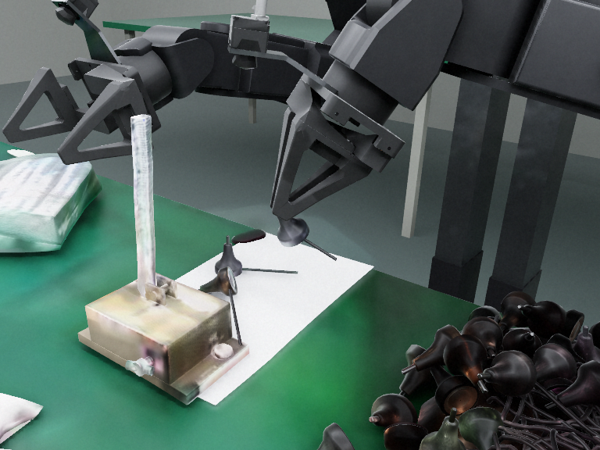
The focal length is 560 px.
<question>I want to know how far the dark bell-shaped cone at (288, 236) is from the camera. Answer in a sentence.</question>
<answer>The depth is 17.3 inches.</answer>
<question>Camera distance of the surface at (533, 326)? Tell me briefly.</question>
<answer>Somewhere near 16.0 inches.</answer>
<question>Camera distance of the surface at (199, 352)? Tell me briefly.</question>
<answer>Roughly 15.5 inches.</answer>
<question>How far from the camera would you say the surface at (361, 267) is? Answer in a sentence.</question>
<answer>I'd say 21.8 inches.</answer>
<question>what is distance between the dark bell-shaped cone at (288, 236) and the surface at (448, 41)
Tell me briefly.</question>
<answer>Looks like 7.2 inches.</answer>
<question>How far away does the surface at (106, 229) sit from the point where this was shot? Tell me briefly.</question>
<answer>Close to 24.3 inches.</answer>
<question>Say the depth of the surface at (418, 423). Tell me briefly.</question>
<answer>14.3 inches or so.</answer>
